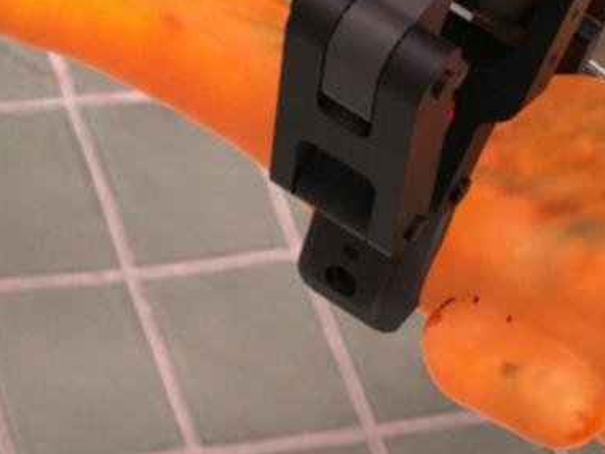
Prompt: Estimate the distance that separates the point at x=260, y=280 and the point at x=56, y=19. Measure in centimetres. Leave out the unit.
Response: 11.1

Prompt: Estimate the distance that separates the point at x=197, y=386 and the point at x=240, y=103. Measure in centimetres. Leave out the unit.
Response: 10.0

Prompt: Estimate the distance that separates the point at x=110, y=307 and the point at x=310, y=71. Measure in centimetres. Leave out the unit.
Response: 19.1

Prompt: What depth would a depth sensor at the camera report for the point at x=56, y=19? Measure in centimetres. Leave out the unit.
Response: 60.7

